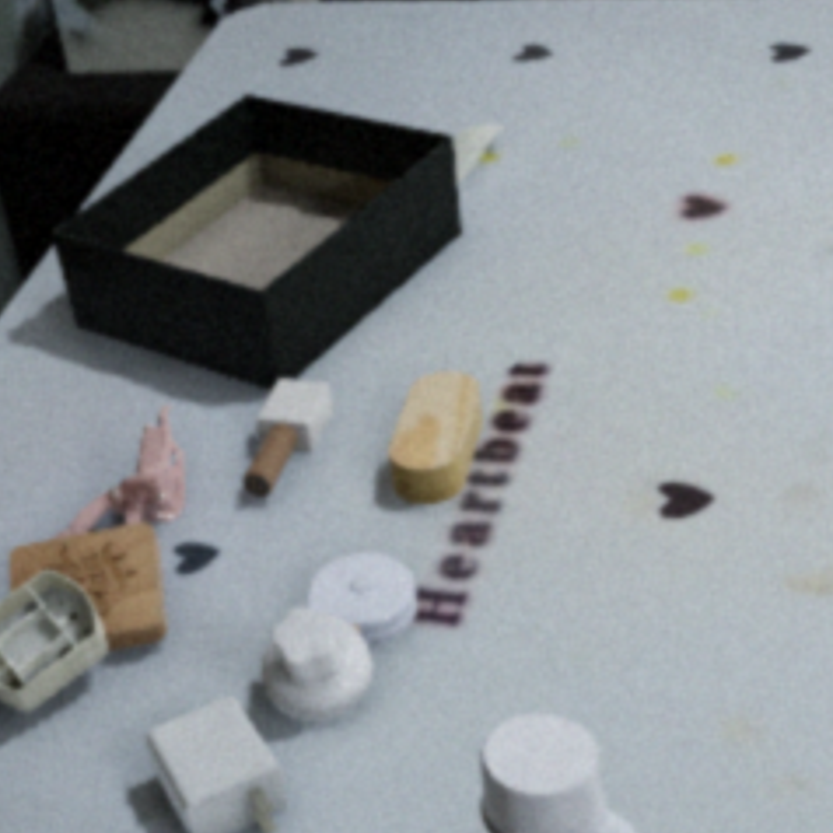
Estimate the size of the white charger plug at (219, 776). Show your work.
Actual span ≈ 5.4 cm
Opposite edges: (189, 714), (244, 825)
Span in the image = √((244 − 189)² + (825 − 714)²) = 124 px
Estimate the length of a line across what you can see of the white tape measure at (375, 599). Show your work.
Actual span ≈ 5.1 cm
Opposite edges: (323, 567), (412, 621)
Span in the image = √((412 − 323)² + (621 − 567)²) = 104 px
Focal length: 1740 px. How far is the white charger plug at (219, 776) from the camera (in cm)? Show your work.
Depth = focal length × actual span / span in the image = 1740 × 5.4 / 124 = 75.8 cm
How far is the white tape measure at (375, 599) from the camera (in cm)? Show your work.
Depth = focal length × actual span / span in the image = 1740 × 5.1 / 104 = 85.3 cm
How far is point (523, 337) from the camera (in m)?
0.999
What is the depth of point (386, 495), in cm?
90.5
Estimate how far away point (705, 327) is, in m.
0.977
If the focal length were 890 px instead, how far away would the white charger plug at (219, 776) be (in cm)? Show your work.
Depth = focal length × actual span / span in the image = 890 × 5.4 / 124 = 38.8 cm
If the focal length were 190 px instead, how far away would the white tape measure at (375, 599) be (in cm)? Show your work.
Depth = focal length × actual span / span in the image = 190 × 5.1 / 104 = 9.3 cm
